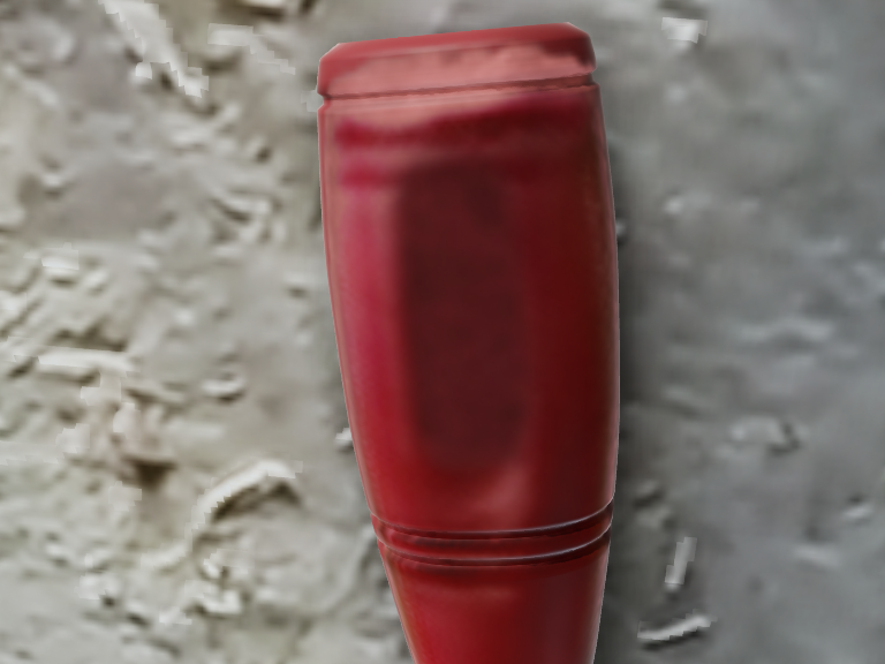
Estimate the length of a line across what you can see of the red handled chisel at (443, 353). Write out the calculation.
Real size ~ 3.5 cm
Endpoints: (339, 362), (619, 339)
Size in pixels = sqrt((619 - 339)**2 + (362 - 339)**2) = 281 px
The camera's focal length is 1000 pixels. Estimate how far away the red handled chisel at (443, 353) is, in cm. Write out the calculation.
Depth = focal length * real size / size in pixels = 1000 * 3.5 / 281 = 12.5 cm
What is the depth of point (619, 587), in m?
0.15
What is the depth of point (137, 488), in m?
0.15
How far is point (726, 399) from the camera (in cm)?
14.6
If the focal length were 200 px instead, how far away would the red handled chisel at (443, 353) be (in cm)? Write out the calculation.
Depth = focal length * real size / size in pixels = 200 * 3.5 / 281 = 2.5 cm
